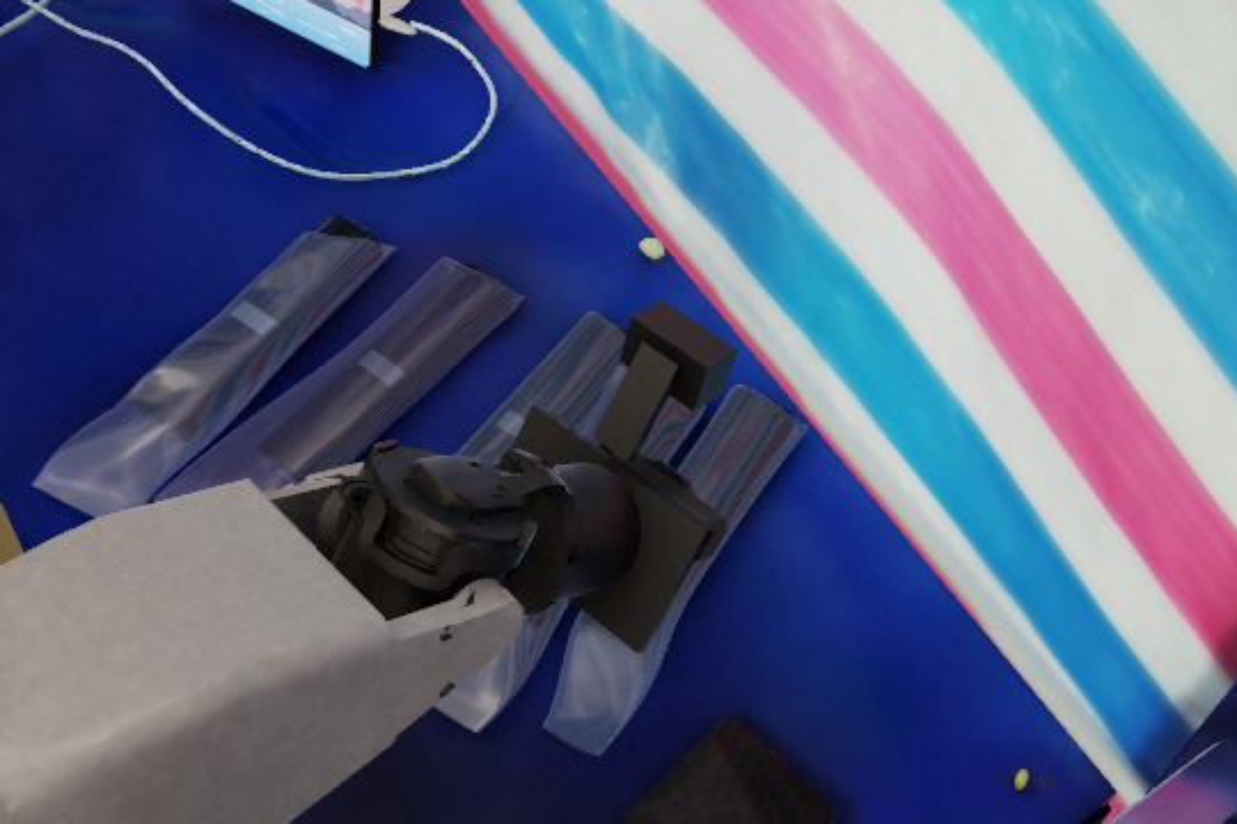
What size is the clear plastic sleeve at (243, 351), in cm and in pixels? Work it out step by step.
Physical span ≈ 22.6 cm
Edges: (69, 505), (371, 240)
Apparent span = √((371 - 69)² + (505 - 240)²) = 402 px
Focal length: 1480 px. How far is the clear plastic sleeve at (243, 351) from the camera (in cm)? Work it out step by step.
Depth = focal length · physical span / apparent span = 1480 · 22.6 / 402 = 83.2 cm
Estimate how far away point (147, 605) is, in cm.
45.8
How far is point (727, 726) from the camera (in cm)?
74.1
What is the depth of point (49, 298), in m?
0.88
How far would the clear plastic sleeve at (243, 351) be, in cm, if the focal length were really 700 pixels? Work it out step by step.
Depth = focal length · physical span / apparent span = 700 · 22.6 / 402 = 39.4 cm
